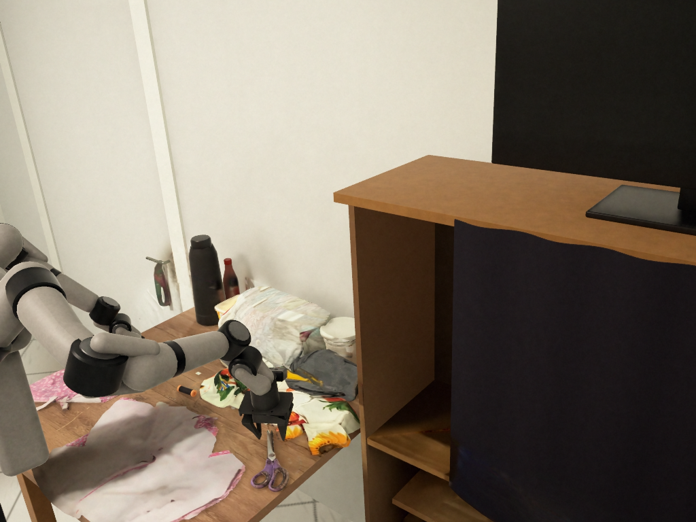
How far does the camera sit from the surface at x=96, y=150 (meters)? No need to be exact. Format: JSON
Answer: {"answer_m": 2.6}
How far apart, point to point, are the tall black flask at x=205, y=264 and the purple handled scissors at x=272, y=470 (meters)? No need to be exact. Format: JSON
Answer: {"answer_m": 0.8}
Depth to the tall black flask at x=205, y=264, please. (in meters) No need to be exact. Format: JSON
Answer: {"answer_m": 2.0}
Identify whichever of the purple handled scissors at x=272, y=470 and the surface at x=686, y=404 lies farther from the camera. Format: JSON
Answer: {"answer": "purple handled scissors at x=272, y=470"}
please estimate depth for the surface at x=58, y=22
(in meters) No need to be exact. Format: JSON
Answer: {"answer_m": 2.4}
Which is the more distant of the surface at x=202, y=291 and the surface at x=305, y=23? Format: JSON
Answer: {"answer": "surface at x=202, y=291"}
